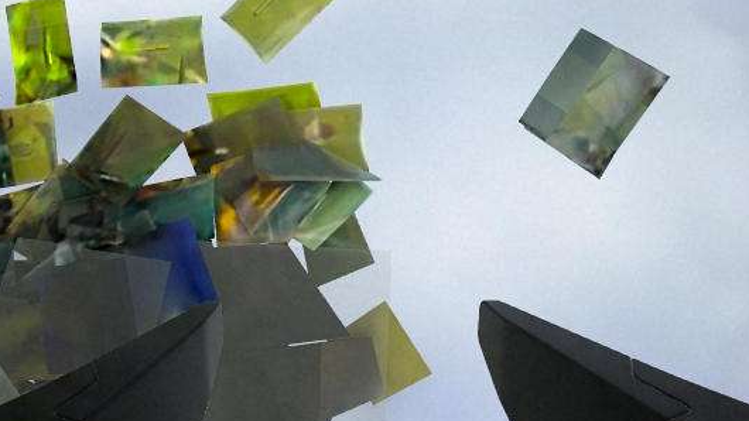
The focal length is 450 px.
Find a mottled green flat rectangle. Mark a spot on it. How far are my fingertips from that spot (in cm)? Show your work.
Where the fingertips would meet: at (350, 323), depth ~ 10.6 cm
Mottled green flat rectangle: at (166, 43), depth ~ 18.1 cm
Ahead = object depth - fingertip depth = 18.1 - 10.6 = 7.5 cm
Right of the fingertips ~ -7.0 cm
Down from the fingertips ~ -8.7 cm
Total distance = sqrt(ahead**2 + right**2 + down**2) = sqrt(7.5**2 + (-7.0)**2 + (-8.7)**2) = 13.5 cm
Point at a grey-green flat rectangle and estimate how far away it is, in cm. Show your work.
Position in the image: (582, 112)
Opposite edges: (558, 150), (625, 51)
Size in pixels = sqrt((625 - 558)**2 + (150 - 51)**2) = 120 px
Real size ~ 4.5 cm
Depth = focal length * real size / size in pixels = 450 * 4.5 / 120 = 16.9 cm
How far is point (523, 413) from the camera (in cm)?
8.4
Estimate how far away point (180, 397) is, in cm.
8.0
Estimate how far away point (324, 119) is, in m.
0.17
